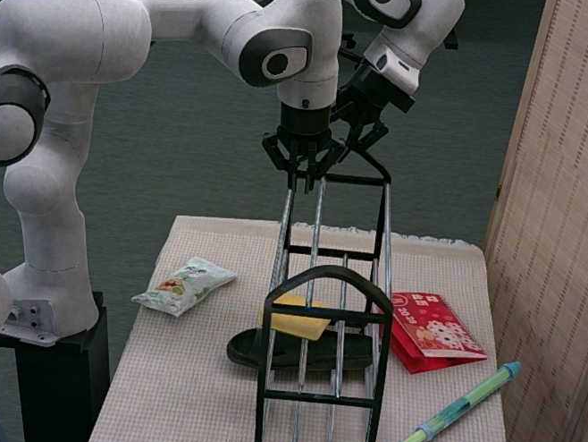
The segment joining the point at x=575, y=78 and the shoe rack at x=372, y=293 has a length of 0.8m.
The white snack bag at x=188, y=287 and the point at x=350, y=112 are 0.6m apart.
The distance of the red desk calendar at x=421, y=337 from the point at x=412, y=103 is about 0.5m.
